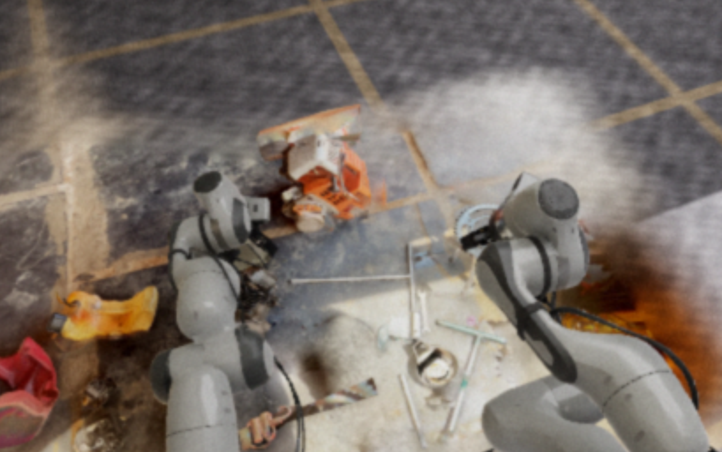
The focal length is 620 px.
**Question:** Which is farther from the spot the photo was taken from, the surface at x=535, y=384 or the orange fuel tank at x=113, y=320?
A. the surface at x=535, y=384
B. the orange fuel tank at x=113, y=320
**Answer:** B

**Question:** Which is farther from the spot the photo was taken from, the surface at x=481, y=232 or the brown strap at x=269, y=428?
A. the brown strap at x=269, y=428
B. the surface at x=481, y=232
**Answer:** A

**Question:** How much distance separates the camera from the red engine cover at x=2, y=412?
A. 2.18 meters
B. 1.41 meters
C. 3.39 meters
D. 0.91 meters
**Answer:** B

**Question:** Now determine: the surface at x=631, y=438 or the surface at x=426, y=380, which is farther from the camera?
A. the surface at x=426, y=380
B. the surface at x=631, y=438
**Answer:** A

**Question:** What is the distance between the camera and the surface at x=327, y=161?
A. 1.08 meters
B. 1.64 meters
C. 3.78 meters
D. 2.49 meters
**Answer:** B

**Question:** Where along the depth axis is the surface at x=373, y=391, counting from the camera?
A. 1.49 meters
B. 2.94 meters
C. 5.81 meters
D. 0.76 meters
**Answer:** A

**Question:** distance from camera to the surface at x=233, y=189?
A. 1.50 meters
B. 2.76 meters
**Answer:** A

